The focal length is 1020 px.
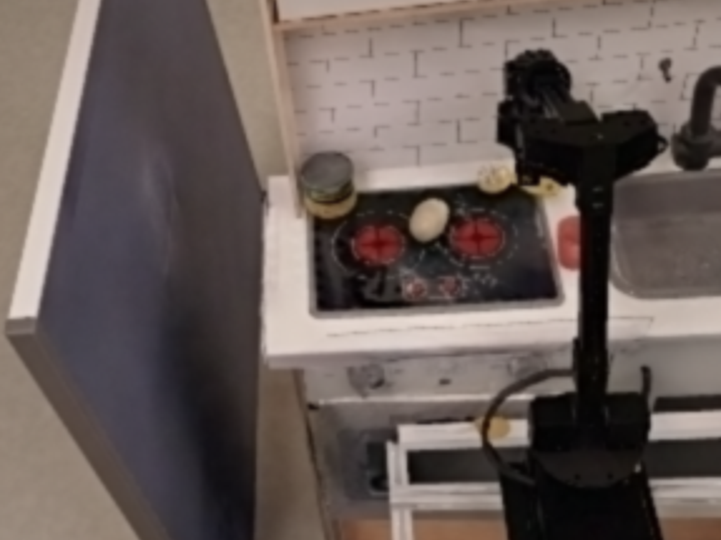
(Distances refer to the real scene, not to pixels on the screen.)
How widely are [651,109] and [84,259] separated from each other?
2.259 ft

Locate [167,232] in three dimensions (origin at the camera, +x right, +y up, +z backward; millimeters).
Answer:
(-264, 52, -1375)

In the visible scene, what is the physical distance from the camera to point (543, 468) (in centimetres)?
99.4

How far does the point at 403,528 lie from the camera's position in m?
1.09

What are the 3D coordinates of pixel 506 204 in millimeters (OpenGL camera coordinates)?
(167, 79, -1274)

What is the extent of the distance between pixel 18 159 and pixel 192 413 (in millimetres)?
1228

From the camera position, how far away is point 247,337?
6.156ft

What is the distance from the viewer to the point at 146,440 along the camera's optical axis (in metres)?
1.18

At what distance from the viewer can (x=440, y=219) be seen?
1224 millimetres

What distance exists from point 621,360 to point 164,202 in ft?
1.99

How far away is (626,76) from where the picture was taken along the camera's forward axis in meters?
1.24

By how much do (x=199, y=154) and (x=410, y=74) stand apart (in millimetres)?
533

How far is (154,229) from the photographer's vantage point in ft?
4.30

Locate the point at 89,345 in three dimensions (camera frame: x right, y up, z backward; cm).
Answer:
(-27.5, -7.7, -101.2)

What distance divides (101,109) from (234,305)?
703mm

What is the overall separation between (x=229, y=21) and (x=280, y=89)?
161.9 centimetres

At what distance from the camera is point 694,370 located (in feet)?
3.99

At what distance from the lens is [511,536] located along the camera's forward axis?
3.447 ft
